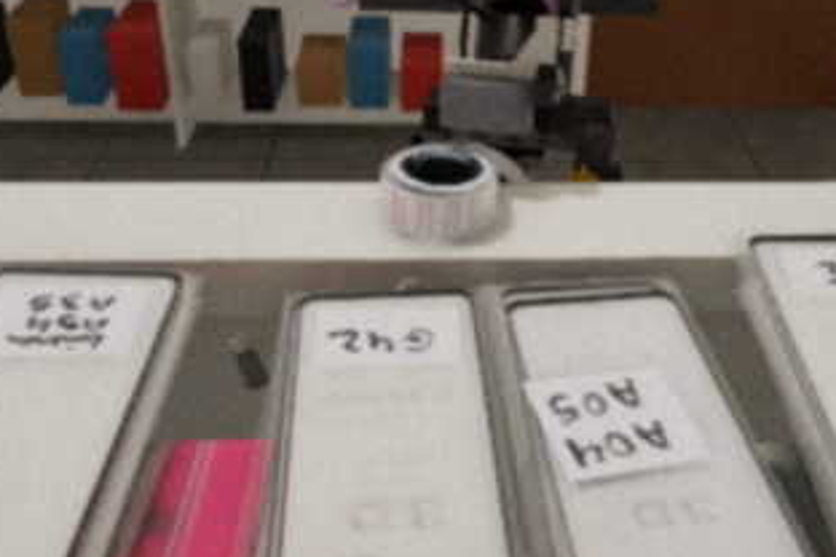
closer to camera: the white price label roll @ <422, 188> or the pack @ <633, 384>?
The pack
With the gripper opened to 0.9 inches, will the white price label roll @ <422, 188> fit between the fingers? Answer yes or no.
No
